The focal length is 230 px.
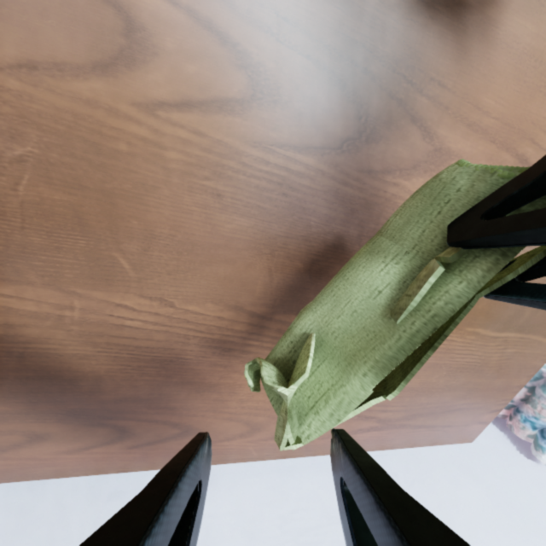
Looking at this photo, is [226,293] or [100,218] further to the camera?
[226,293]

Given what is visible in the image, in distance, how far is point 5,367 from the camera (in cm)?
26.8

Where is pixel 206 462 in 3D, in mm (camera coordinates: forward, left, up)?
(88, 25, -71)

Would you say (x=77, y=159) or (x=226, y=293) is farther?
(x=226, y=293)

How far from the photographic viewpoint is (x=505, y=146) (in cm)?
26.7

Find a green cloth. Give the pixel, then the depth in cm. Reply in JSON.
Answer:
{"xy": [347, 325], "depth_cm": 13.8}

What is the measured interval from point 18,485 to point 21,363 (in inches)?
9.79

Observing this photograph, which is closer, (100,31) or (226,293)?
(100,31)

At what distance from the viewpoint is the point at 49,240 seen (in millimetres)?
220

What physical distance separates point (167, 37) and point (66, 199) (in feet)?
0.514

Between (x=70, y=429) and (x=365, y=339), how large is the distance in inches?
16.94

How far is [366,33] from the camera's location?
19.8 centimetres

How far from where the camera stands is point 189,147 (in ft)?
0.687

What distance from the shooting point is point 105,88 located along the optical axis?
0.182 meters

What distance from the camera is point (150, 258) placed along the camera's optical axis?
24.6cm

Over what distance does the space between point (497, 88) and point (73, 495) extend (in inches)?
29.82

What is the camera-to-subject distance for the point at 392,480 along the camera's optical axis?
0.063 m

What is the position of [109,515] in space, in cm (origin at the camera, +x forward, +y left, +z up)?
(34.5, 24.2, -35.9)
